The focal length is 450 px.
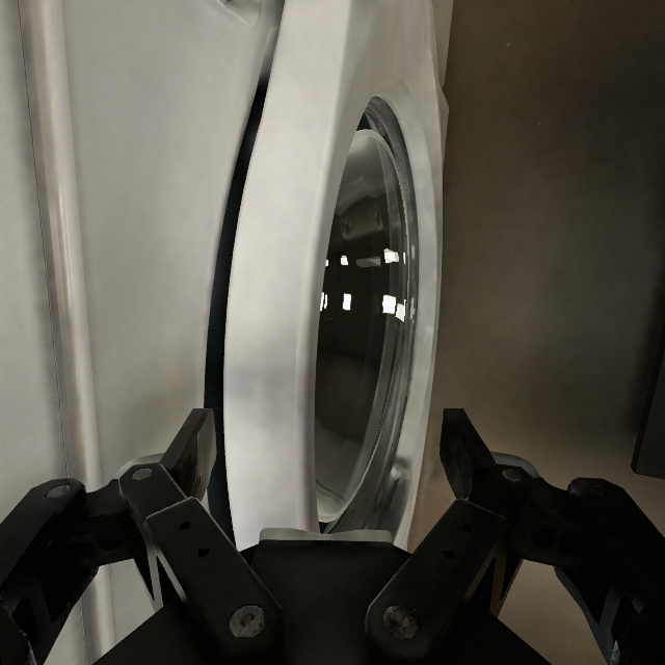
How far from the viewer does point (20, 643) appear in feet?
0.241

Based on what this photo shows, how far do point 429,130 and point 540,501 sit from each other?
0.435 meters

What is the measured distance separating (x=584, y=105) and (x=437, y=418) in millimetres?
680

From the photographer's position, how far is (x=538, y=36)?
816 millimetres

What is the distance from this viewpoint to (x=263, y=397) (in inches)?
7.88

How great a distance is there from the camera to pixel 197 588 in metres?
0.079

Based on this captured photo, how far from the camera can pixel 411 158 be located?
0.478m

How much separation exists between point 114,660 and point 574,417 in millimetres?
1010

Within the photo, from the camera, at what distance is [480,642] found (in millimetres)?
78

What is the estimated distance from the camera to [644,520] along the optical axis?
101mm

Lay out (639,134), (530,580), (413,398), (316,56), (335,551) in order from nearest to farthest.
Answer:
(335,551)
(316,56)
(413,398)
(639,134)
(530,580)

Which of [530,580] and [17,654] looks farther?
[530,580]

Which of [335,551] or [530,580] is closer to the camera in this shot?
[335,551]

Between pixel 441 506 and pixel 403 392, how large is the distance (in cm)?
60.6

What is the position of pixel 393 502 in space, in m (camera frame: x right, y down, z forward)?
(0.066, 0.185, 0.487)

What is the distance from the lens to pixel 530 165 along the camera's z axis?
2.826 feet

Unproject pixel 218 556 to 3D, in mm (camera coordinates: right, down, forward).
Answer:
(-22, 43, 86)
